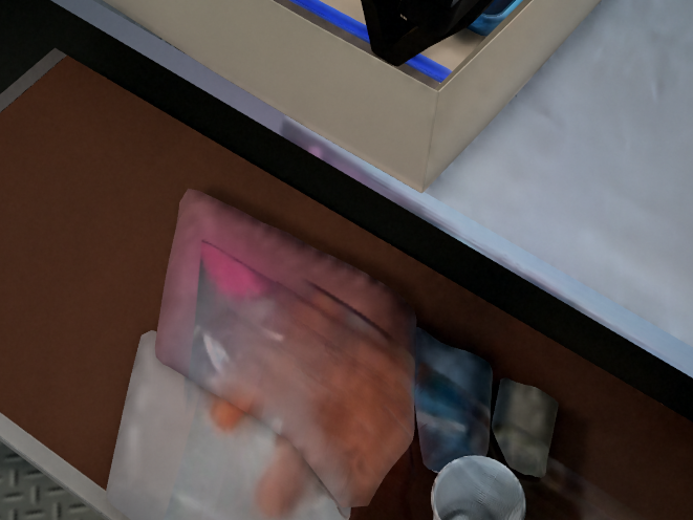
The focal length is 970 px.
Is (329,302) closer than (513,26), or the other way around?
(513,26)

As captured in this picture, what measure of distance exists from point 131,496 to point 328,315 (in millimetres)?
223

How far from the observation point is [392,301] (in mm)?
856

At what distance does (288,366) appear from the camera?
0.806 m

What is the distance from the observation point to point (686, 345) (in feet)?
1.226

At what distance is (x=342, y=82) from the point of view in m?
0.388

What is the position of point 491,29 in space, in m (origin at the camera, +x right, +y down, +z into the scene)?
(0.067, -0.107, 0.451)

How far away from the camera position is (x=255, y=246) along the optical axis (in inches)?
33.88

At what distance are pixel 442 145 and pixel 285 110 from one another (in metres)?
0.075

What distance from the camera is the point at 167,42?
45.0 centimetres

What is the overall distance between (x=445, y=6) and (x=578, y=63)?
14.2cm

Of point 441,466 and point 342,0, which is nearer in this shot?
point 342,0

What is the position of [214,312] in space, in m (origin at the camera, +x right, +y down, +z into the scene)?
(-0.113, 0.045, 0.830)

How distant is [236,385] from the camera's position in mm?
832

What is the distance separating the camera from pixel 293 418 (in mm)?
813

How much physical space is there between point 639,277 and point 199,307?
510 millimetres

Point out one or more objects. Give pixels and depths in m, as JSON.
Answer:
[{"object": "large box", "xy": [355, 87], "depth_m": 0.385}, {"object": "wrapped pack", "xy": [512, 428], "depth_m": 0.865}, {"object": "blue pen", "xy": [328, 16], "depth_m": 0.451}]

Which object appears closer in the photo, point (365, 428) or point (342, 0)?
point (342, 0)
